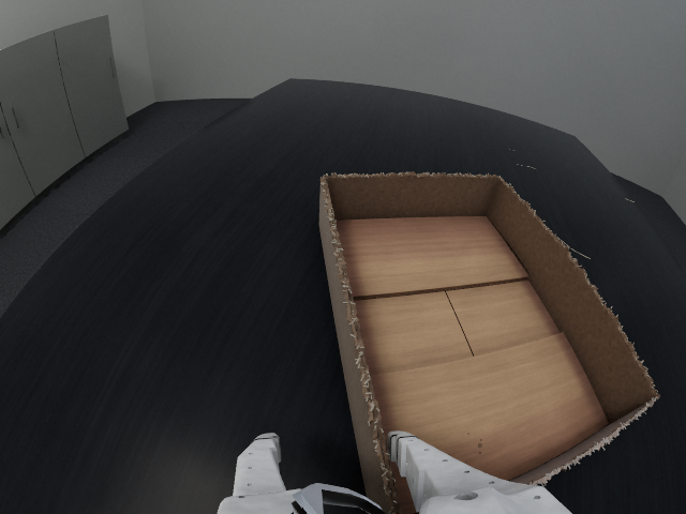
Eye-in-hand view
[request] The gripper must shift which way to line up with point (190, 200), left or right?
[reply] left
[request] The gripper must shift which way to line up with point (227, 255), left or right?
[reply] left
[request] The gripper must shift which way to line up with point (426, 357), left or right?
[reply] right
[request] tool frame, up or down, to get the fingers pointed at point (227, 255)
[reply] up
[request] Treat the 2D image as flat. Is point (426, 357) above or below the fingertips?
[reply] above
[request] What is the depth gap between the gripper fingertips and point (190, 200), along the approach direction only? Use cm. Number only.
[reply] 16.4
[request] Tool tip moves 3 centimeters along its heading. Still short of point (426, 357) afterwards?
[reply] yes
